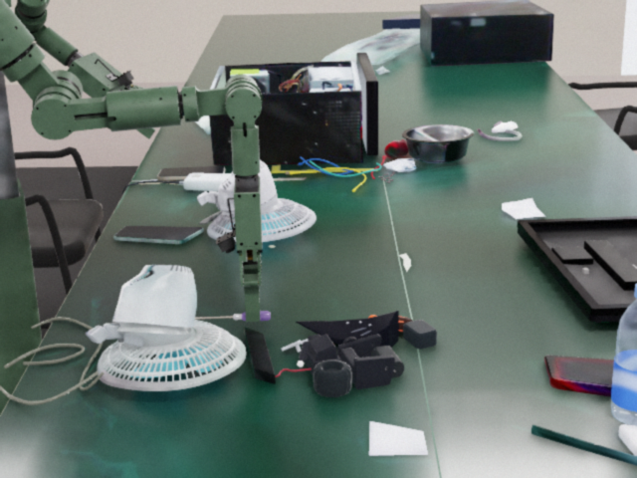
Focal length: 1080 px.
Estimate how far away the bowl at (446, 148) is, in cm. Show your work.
True size ≈ 15.2 cm
Edges: (407, 143), (468, 143)
Size in pixels = 468 − 407 = 61 px
Depth = focal length × true size / size in pixels = 1080 × 15.2 / 61 = 269.1 cm
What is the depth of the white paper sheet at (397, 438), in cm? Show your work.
True size ≈ 7.5 cm
Edges: (369, 438), (424, 438)
Size in pixels = 424 − 369 = 55 px
Depth = focal length × true size / size in pixels = 1080 × 7.5 / 55 = 147.3 cm
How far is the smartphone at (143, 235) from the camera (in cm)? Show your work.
True size ≈ 16.8 cm
Edges: (114, 235), (196, 235)
Size in pixels = 196 − 114 = 82 px
Depth = focal length × true size / size in pixels = 1080 × 16.8 / 82 = 221.3 cm
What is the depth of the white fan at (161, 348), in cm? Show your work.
True size ≈ 17.5 cm
Edges: (121, 290), (190, 388)
Size in pixels = √((190 − 121)² + (388 − 290)²) = 120 px
Depth = focal length × true size / size in pixels = 1080 × 17.5 / 120 = 157.5 cm
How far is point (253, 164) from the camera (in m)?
1.675
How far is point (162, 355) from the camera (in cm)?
162.3
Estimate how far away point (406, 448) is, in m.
1.432
